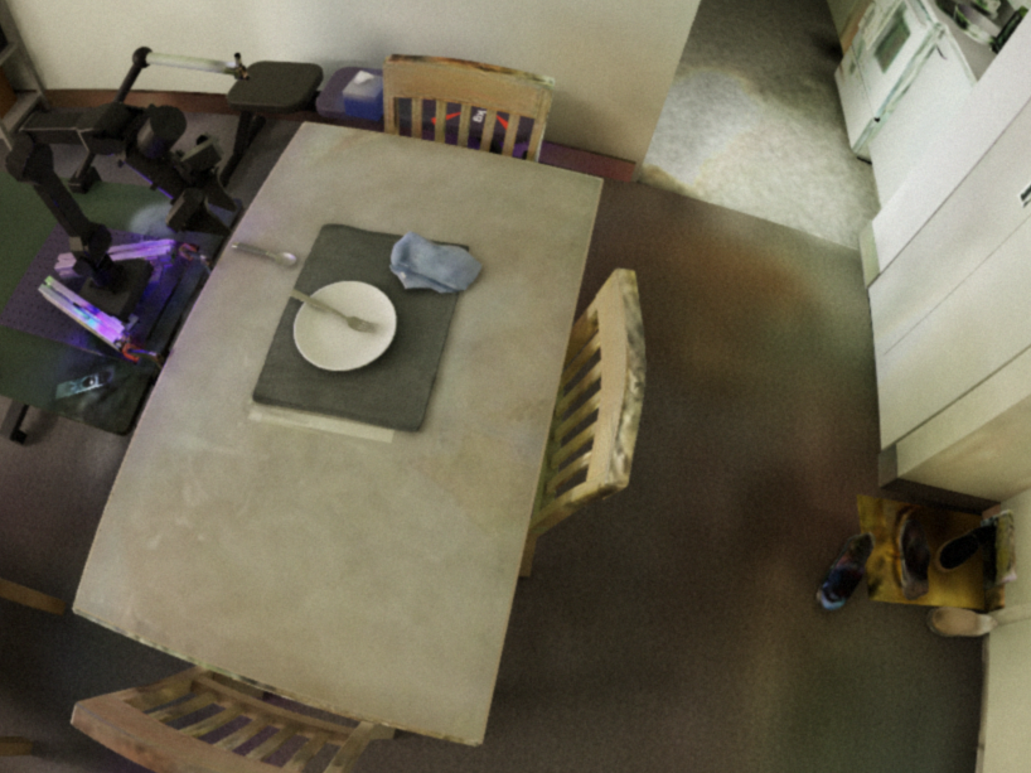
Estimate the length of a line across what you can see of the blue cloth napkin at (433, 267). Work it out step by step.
Physical size ≈ 17.1 cm
Opposite edges: (392, 254), (473, 280)
Size in the image = √((473 − 392)² + (280 − 254)²) = 85 px
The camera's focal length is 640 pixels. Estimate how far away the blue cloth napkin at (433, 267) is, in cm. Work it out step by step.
Distance = focal length × physical size / size in the image = 640 × 17.1 / 85 = 128.8 cm
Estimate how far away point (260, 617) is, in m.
0.93
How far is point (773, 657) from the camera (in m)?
1.77
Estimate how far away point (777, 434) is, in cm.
209.5
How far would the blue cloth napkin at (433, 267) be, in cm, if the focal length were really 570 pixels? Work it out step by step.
Distance = focal length × physical size / size in the image = 570 × 17.1 / 85 = 114.7 cm
